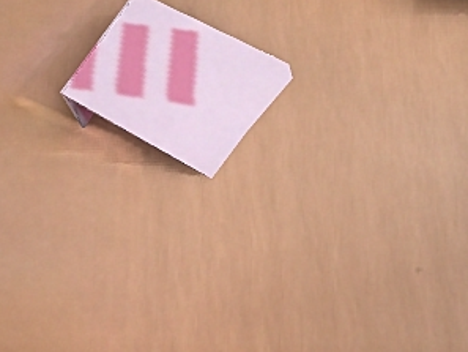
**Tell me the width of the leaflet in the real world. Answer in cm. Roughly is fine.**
around 9cm

